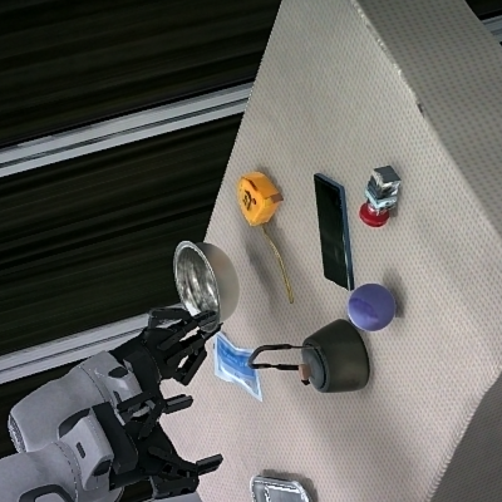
the orange tape measure depth value - 4.4 m
range the small steel bowl at x=207, y=270 to the dark teapot at x=349, y=355 - 0.4 m
